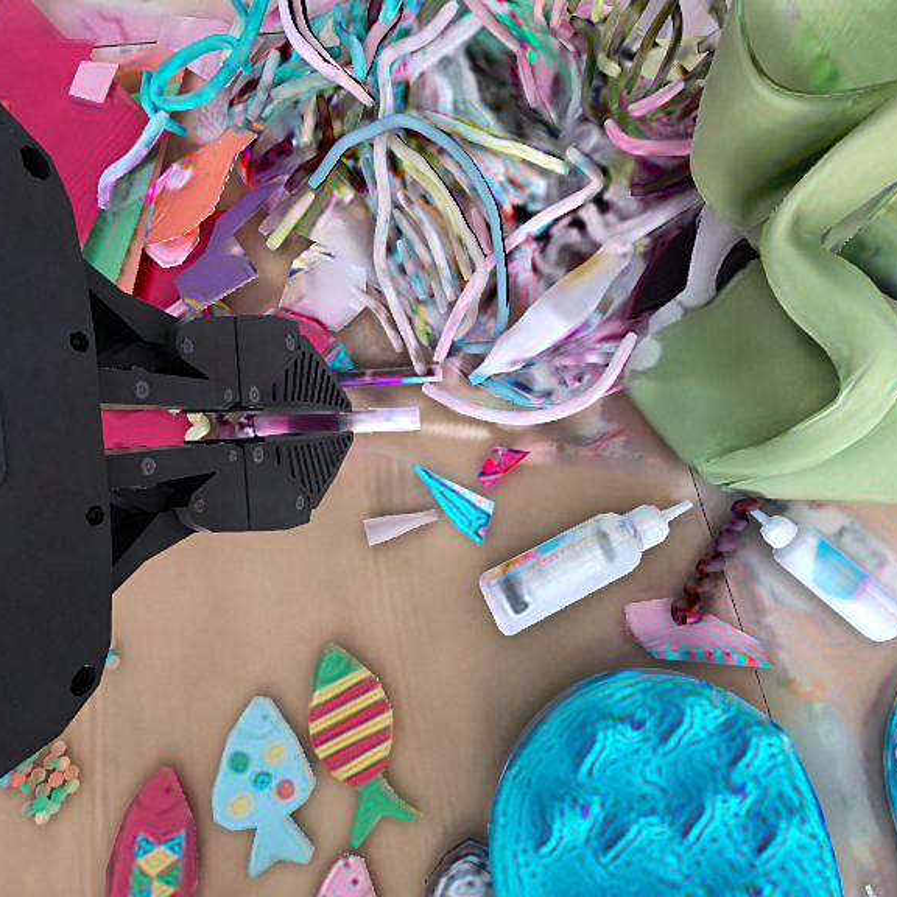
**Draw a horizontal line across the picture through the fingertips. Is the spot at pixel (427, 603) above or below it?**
Below

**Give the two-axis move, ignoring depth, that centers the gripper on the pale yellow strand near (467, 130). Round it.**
2 inches to the right / 6 inches up

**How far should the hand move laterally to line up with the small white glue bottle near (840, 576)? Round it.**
9 inches to the right

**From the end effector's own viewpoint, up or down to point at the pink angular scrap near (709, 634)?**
Down

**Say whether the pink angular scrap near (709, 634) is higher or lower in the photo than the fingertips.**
Lower

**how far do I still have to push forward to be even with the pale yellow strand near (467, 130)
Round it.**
3 inches

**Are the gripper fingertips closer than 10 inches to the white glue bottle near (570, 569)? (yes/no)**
Yes

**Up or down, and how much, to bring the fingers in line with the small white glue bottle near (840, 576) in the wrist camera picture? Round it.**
3 inches down

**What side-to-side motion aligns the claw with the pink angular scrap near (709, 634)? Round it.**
7 inches to the right

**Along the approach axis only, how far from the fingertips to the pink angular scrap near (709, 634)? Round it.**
2 inches

